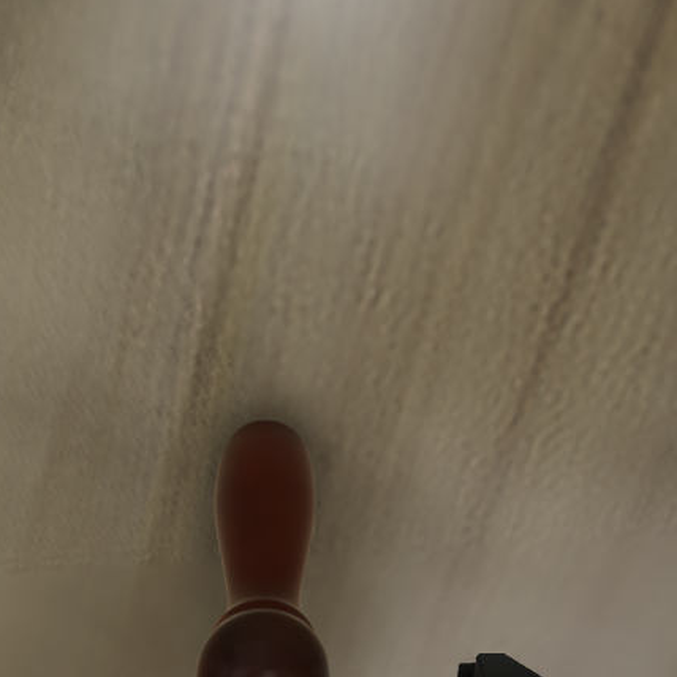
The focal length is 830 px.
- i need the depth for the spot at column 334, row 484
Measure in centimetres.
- 17.5 cm
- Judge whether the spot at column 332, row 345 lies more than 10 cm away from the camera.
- Yep
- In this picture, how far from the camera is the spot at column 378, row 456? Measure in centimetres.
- 17.3 cm
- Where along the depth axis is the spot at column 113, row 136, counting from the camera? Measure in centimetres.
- 14.8 cm
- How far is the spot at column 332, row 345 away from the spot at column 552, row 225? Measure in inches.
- 1.9 in
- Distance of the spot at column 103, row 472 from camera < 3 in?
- Nope
